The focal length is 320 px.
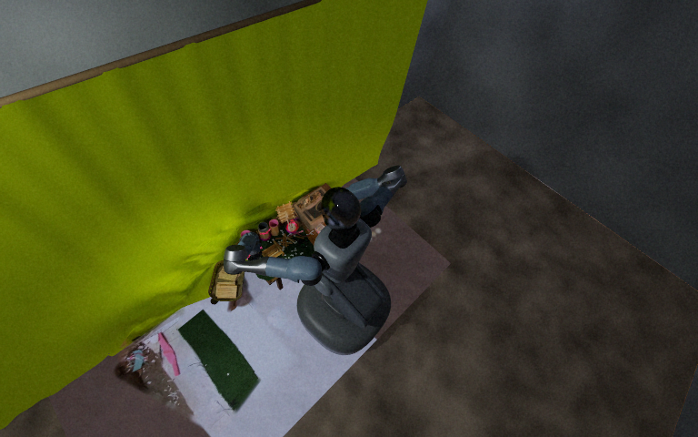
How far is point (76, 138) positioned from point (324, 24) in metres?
1.051

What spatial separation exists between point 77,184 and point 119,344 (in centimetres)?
132.3

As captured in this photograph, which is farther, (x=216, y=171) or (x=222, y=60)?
(x=216, y=171)

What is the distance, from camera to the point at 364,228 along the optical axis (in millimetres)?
1482

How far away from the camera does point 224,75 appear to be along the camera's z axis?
1.255 m

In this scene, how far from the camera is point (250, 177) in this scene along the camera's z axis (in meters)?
1.706

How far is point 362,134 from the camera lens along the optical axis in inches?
92.59

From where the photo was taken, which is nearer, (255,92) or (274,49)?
(274,49)

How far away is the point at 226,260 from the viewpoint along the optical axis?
4.633 ft

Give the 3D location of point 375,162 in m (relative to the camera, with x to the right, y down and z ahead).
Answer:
(0.249, -0.519, 2.976)

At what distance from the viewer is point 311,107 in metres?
1.747

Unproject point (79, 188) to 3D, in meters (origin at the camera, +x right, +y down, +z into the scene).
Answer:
(-0.971, -0.106, 1.154)

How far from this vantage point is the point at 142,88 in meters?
1.082

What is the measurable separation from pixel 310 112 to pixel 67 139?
1.062 metres

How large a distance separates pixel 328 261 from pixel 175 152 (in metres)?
0.793

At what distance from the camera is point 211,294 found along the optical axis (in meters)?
2.008

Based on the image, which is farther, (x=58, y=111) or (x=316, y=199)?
(x=316, y=199)
